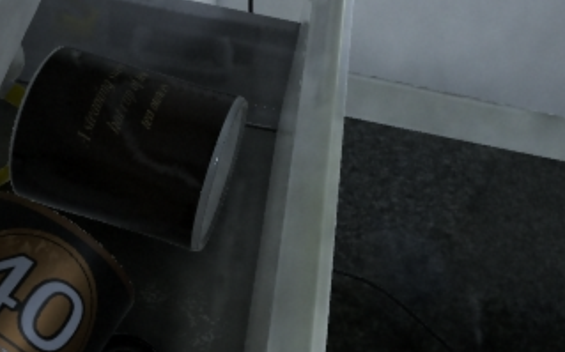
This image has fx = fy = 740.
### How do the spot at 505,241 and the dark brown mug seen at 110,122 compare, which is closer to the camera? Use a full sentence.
Of the spot at 505,241 and the dark brown mug seen at 110,122, the one in front from the camera's view is the dark brown mug seen at 110,122.

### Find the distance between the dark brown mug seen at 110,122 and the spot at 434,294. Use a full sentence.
The spot at 434,294 lies at a distance from the dark brown mug seen at 110,122 of about 97.6 centimetres.

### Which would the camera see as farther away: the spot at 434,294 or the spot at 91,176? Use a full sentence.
Of the spot at 434,294 and the spot at 91,176, the more distant from the viewpoint is the spot at 434,294.

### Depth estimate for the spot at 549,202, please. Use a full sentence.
The scene depth at the spot at 549,202 is 141.3 centimetres.

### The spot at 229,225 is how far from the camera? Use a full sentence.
Along the camera's viewing axis, the spot at 229,225 is 43.9 centimetres out.

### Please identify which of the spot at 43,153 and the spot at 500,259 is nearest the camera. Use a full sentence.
Of the two, the spot at 43,153 and the spot at 500,259, the one nearest the camera is the spot at 43,153.

